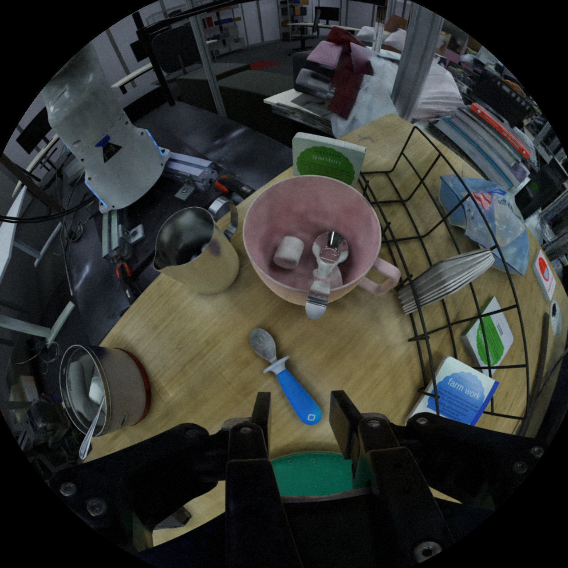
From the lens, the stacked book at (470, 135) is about 32.8 cm away.
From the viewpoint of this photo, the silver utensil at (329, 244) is 26.1 cm away.
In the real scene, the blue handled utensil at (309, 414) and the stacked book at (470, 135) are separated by 75.4 cm, point to point.
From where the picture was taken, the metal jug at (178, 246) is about 24.0 cm away.
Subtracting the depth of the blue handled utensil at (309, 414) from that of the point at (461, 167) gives 12.6 cm.
